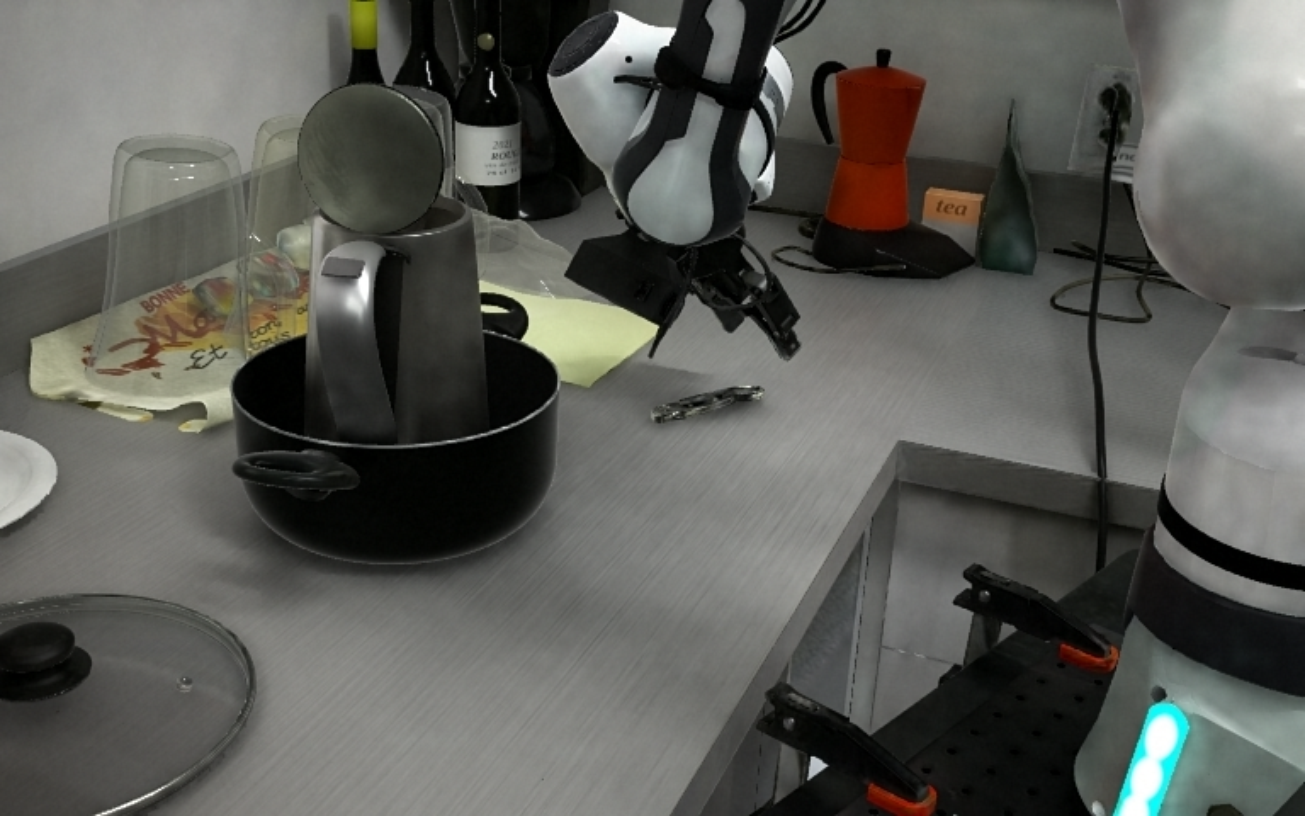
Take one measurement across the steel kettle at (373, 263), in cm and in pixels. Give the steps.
Actual span ≈ 11.9 cm
Edge pixels: (309, 265), (477, 261)
Apparent span = √((477 - 309)² + (265 - 261)²) = 168 px
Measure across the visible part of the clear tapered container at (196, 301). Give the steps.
Actual span ≈ 22.7 cm
Edge pixels: (184, 396), (218, 141)
Apparent span = √((218 - 184)² + (396 - 141)²) = 257 px
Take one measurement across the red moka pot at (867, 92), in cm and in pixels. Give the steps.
Actual span ≈ 18.3 cm
Edge pixels: (850, 227), (870, 66)
Apparent span = √((870 - 850)² + (227 - 66)²) = 162 px
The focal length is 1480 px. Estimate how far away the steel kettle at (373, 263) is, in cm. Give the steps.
Depth = focal length × actual span / apparent span = 1480 × 11.9 / 168 = 104.8 cm
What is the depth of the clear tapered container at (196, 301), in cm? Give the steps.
Depth = focal length × actual span / apparent span = 1480 × 22.7 / 257 = 130.7 cm
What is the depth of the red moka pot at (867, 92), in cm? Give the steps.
Depth = focal length × actual span / apparent span = 1480 × 18.3 / 162 = 167.2 cm
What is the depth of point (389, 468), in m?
1.007
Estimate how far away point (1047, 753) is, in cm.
83.3
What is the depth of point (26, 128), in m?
1.339
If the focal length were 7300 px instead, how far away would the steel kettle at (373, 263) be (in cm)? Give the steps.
Depth = focal length × actual span / apparent span = 7300 × 11.9 / 168 = 517.1 cm
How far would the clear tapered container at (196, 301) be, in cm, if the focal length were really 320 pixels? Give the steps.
Depth = focal length × actual span / apparent span = 320 × 22.7 / 257 = 28.3 cm
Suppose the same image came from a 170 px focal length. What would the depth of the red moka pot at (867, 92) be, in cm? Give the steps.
Depth = focal length × actual span / apparent span = 170 × 18.3 / 162 = 19.2 cm
